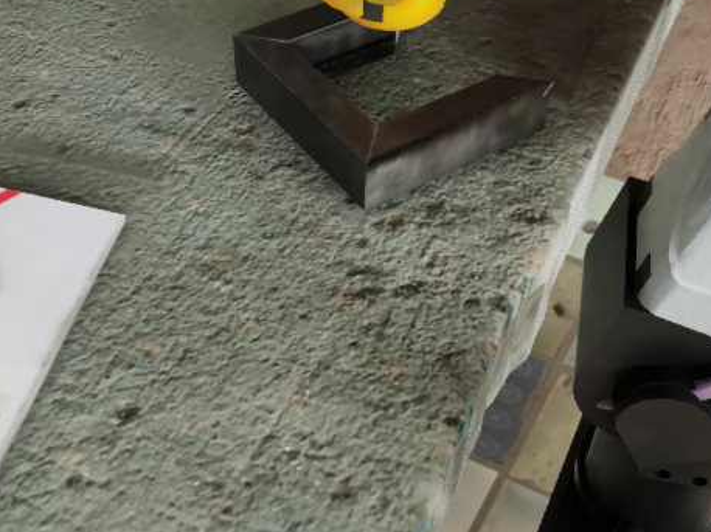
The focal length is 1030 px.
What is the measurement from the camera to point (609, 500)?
1.424ft

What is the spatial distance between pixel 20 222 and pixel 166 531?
0.698 feet

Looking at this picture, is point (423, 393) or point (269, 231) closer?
point (423, 393)

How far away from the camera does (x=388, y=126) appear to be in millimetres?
589

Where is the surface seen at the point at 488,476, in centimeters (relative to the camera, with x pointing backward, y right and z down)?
(-140.8, 18.1, 28.9)

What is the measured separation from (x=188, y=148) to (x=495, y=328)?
0.738 feet

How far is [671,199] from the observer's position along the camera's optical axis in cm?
33.7

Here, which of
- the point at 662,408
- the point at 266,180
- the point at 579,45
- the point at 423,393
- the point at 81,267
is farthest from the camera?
the point at 579,45

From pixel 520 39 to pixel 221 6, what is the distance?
0.700 feet

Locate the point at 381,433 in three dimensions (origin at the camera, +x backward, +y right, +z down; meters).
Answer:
(-0.488, 0.012, 0.080)

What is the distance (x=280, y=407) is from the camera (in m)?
0.497

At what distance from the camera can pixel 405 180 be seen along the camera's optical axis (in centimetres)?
59.9

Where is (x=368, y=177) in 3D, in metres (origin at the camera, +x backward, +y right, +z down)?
(-0.577, 0.007, -0.049)

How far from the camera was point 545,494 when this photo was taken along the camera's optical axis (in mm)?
1392

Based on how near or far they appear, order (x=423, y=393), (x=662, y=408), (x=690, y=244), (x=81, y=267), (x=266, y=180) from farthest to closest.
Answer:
1. (x=266, y=180)
2. (x=81, y=267)
3. (x=423, y=393)
4. (x=662, y=408)
5. (x=690, y=244)

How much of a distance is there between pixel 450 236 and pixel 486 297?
0.159 ft

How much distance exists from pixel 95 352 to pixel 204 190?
0.434ft

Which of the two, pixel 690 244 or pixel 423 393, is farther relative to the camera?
pixel 423 393

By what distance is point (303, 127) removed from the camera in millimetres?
618

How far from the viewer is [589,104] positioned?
0.670 metres

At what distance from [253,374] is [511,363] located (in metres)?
0.183

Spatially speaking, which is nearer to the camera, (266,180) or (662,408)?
(662,408)

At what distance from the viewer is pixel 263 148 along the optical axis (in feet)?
2.077
